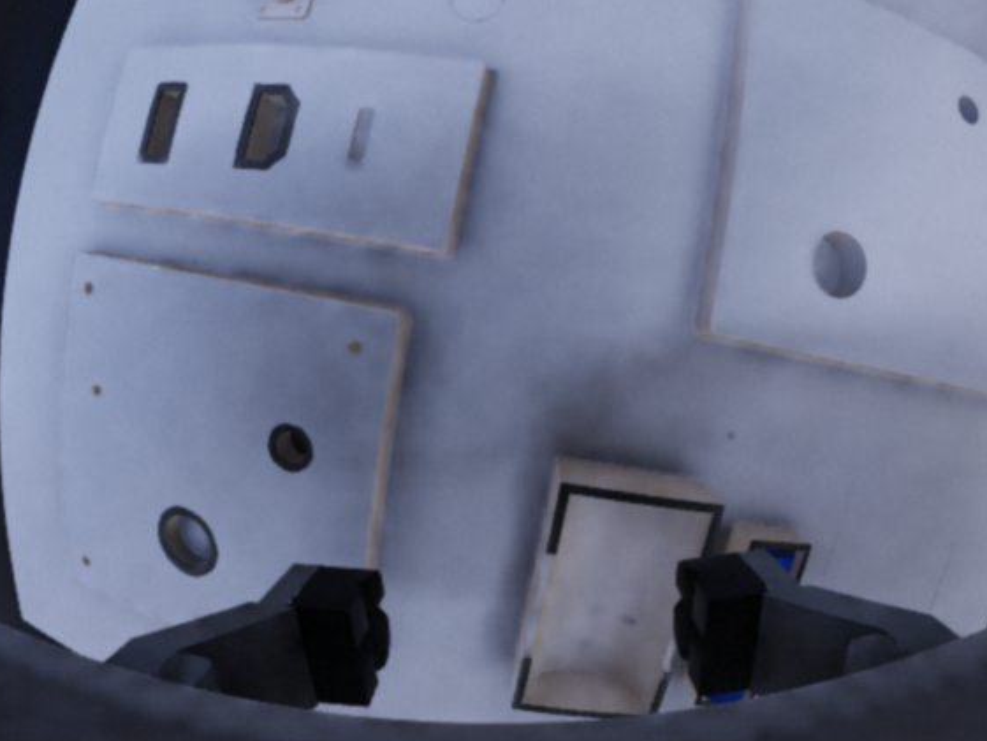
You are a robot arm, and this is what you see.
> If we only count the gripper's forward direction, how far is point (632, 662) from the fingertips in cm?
5
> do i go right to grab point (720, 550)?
yes
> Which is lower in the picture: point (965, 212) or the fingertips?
the fingertips
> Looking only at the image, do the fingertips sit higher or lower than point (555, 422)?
lower
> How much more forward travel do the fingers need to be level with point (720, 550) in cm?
5
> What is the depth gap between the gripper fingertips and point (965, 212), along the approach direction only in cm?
4
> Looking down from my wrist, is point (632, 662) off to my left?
no
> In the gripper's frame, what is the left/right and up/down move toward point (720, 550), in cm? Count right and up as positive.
(5, -2)
